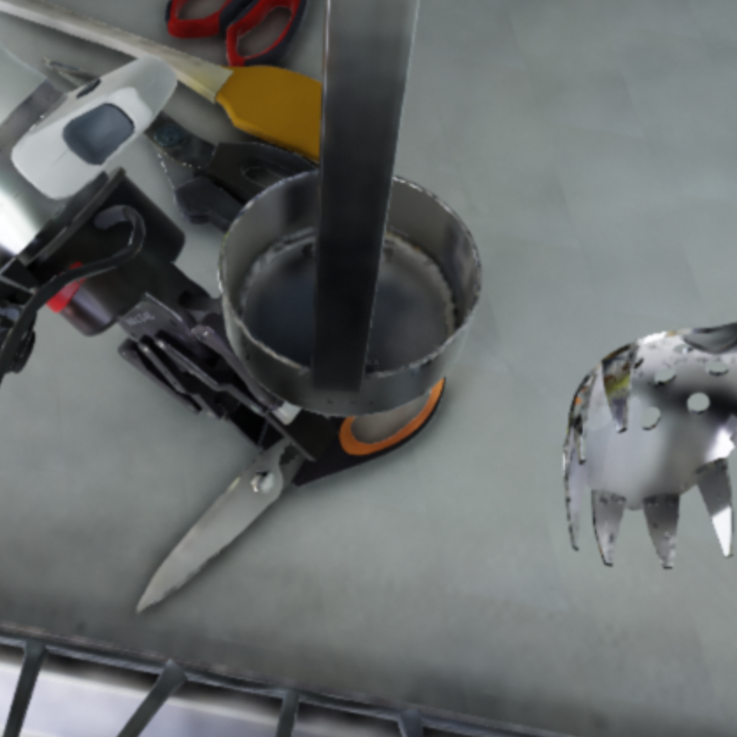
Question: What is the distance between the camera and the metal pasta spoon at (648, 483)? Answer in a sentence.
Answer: The metal pasta spoon at (648, 483) sits 13.1in from the camera.

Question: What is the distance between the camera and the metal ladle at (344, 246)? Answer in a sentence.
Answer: The metal ladle at (344, 246) sits 8.6in from the camera.

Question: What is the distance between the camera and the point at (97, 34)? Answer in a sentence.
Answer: The point at (97, 34) sits 32.6in from the camera.

